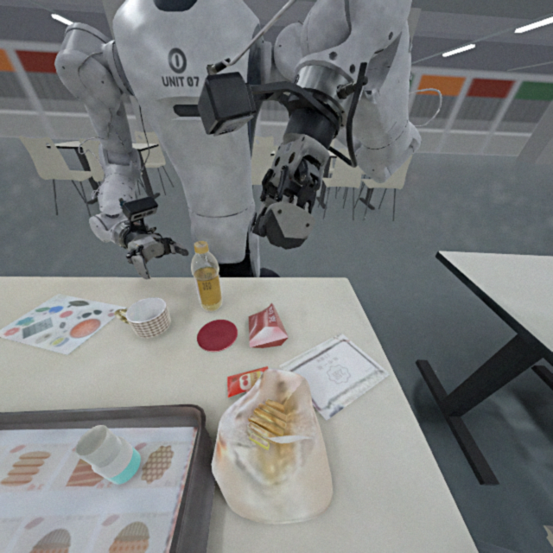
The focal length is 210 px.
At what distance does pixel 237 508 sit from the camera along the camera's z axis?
0.269m

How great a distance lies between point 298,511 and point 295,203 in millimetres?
384

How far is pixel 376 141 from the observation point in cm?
36.9

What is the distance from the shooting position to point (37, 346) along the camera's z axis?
0.454m

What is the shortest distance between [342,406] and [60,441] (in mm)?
447

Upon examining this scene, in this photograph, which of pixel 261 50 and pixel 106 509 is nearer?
pixel 106 509

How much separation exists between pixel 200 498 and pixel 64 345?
1.406ft

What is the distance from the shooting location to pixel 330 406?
14.94 inches

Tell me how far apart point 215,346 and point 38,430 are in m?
0.286

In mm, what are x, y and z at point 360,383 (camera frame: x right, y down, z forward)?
(165, 209, 416)

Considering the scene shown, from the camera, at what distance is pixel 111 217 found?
1.874 feet

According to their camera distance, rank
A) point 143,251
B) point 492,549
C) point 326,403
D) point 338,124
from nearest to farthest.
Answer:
point 338,124, point 326,403, point 143,251, point 492,549

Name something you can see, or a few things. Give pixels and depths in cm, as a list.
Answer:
- white patterned cup (149, 320): 44.7 cm
- clear tea bottle (208, 288): 50.3 cm
- white paper napkin (331, 379): 41.9 cm
- dark tray (188, 530): 24.8 cm
- colourful sticker sheet (58, 316): 52.1 cm
- red round coaster (215, 340): 48.2 cm

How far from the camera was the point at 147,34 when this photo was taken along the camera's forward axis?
39.9 centimetres

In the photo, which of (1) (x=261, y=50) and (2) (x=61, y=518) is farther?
(1) (x=261, y=50)

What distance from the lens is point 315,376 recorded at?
1.390ft

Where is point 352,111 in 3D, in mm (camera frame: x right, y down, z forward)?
(73, -158, 205)

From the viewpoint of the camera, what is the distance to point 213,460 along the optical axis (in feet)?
0.907
